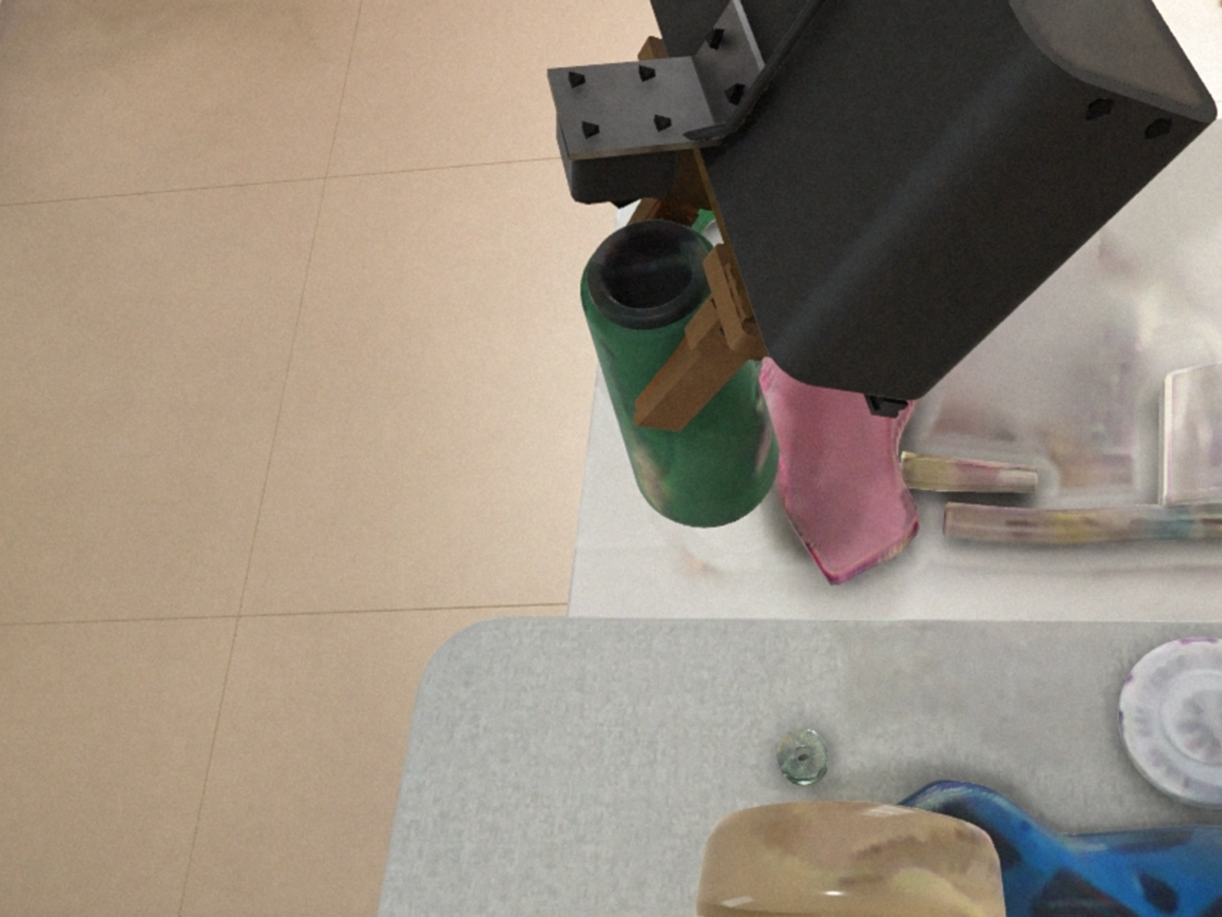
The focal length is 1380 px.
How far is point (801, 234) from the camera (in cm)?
28.0
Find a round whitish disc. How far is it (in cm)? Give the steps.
Location: (1218, 748)
Opposite edges: (1209, 637), (1209, 809)
Size in pixels = 809 − 637 = 172 px
Actual size ≈ 6.9 cm
Distance from the camera = focal length × actual size ÷ size in pixels = 1380 × 6.9 ÷ 172 = 55.4 cm
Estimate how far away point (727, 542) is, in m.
0.666
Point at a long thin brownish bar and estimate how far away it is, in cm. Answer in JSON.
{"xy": [1050, 525], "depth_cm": 63.0}
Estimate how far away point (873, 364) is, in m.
0.287
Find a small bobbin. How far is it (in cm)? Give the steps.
Location: (790, 764)
Opposite edges: (802, 729), (802, 784)
Size in pixels = 784 − 729 = 55 px
Actual size ≈ 2.2 cm
Distance from the camera = focal length × actual size ÷ size in pixels = 1380 × 2.2 ÷ 55 = 55.2 cm
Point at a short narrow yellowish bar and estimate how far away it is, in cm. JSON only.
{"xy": [919, 466], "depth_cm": 65.3}
